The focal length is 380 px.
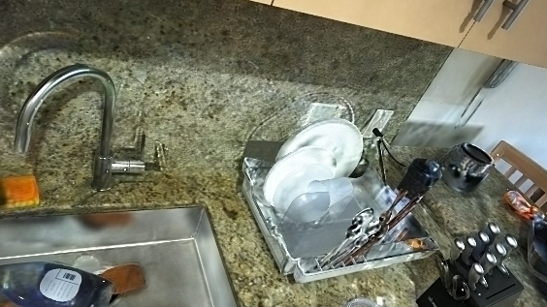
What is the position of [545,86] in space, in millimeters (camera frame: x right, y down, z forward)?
(1071, -264, 1536)

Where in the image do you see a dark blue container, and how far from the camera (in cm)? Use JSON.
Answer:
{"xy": [19, 283], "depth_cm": 78.4}

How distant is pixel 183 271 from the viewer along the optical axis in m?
1.02

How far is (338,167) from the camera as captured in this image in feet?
3.67

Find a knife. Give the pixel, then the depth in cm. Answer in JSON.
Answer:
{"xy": [472, 278], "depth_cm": 82.8}

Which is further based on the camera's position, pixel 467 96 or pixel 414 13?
pixel 467 96

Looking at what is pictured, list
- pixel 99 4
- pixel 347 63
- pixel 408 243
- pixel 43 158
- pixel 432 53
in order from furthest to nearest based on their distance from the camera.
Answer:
pixel 432 53
pixel 347 63
pixel 408 243
pixel 43 158
pixel 99 4

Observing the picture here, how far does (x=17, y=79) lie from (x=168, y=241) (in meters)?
0.55

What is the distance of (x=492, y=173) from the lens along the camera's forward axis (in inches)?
59.30

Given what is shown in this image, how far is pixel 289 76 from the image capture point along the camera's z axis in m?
1.01

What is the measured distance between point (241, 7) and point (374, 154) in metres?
0.77

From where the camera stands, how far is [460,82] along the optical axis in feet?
4.34

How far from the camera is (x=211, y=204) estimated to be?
1029mm

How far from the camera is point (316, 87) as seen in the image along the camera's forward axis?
1.07 m

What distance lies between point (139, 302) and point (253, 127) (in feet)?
1.76

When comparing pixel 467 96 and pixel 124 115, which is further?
pixel 467 96

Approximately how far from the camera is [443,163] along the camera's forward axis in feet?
4.39

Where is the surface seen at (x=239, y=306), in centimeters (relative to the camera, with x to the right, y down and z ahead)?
(-7.5, 33.3, 83.2)

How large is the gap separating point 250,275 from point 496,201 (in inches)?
37.01
